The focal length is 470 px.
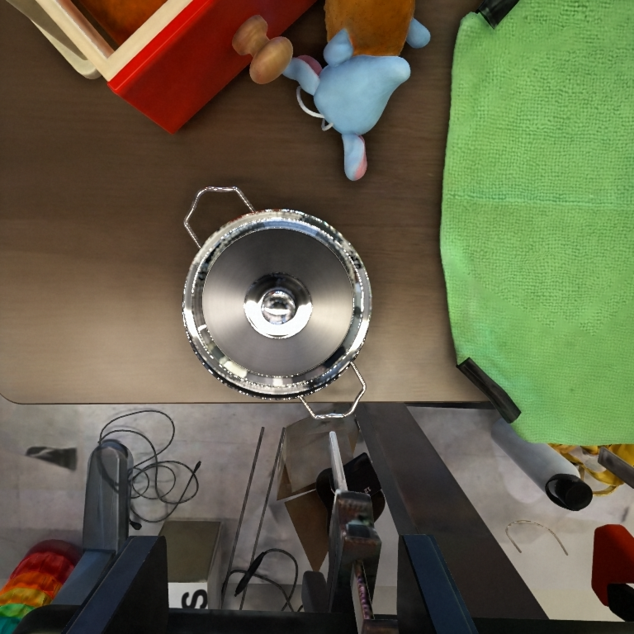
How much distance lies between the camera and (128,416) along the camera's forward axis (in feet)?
3.295

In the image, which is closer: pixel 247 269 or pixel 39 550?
pixel 247 269

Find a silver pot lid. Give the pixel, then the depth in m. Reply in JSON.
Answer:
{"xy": [253, 290], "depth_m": 0.244}

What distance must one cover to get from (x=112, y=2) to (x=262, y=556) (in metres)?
1.100

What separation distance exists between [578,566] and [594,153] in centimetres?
119.5

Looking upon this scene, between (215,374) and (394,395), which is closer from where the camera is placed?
(215,374)

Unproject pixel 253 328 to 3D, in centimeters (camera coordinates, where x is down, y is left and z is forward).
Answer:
(0.6, 3.4, 24.8)

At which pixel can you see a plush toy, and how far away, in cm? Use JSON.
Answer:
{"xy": [355, 57], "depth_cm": 23.4}

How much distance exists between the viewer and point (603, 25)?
26.0cm

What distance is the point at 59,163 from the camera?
26.2 centimetres

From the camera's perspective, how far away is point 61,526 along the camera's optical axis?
103.7cm

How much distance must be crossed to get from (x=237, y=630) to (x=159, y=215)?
223 mm

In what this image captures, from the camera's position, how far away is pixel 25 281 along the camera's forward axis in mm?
271

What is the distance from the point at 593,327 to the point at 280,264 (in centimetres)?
19.7

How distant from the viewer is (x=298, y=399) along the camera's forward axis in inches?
11.48

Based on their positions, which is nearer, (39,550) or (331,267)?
(331,267)

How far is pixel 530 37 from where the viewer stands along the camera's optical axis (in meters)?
0.259

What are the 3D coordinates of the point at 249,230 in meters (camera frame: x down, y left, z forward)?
(-0.044, 0.034, 0.240)

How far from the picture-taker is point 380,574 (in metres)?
1.102
